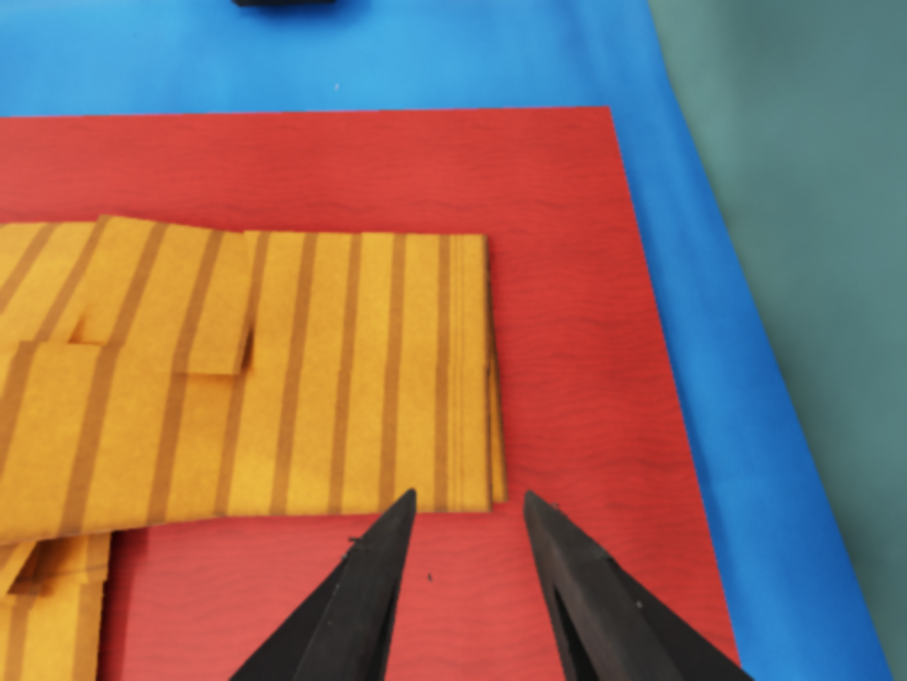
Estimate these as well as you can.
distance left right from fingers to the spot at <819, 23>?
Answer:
0.252 metres to the right
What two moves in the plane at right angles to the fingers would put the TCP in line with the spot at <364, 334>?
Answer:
0.053 metres to the left; 0.024 metres up
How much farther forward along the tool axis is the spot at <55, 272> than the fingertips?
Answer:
Around 0.080 metres
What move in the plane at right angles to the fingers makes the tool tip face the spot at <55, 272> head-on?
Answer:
0.197 metres to the left; 0.058 metres up
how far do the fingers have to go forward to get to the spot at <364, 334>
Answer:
Around 0.084 metres
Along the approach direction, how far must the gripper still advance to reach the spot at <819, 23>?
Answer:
Around 0.230 metres
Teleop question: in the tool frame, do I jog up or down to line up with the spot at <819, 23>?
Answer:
Up
